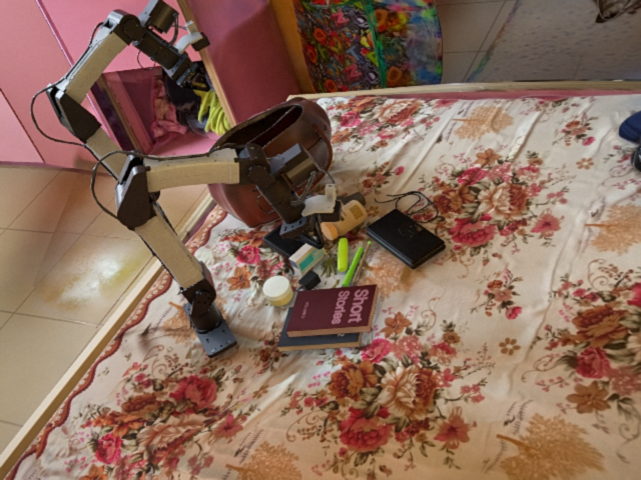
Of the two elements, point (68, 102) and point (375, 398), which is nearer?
point (375, 398)

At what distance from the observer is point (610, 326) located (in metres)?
1.56

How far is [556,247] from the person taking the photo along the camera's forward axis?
1772 mm

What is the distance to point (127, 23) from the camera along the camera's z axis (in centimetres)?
197.7

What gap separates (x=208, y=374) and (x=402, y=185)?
67.1cm

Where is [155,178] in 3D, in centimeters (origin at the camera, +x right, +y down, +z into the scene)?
(-31.5, -11.8, 164.2)

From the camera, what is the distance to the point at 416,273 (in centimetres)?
185.2

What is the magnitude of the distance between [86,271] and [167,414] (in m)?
1.27

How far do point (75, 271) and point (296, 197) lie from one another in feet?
4.65

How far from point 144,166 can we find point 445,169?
0.81 meters

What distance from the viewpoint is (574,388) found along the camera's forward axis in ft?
4.86

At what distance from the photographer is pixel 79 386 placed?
74.57 inches

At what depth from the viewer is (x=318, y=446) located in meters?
1.56

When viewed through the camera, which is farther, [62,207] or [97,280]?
[62,207]

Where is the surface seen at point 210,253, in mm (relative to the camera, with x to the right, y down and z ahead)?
(-268, 33, 2094)

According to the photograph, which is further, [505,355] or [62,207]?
[62,207]

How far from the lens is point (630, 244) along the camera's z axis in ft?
5.58
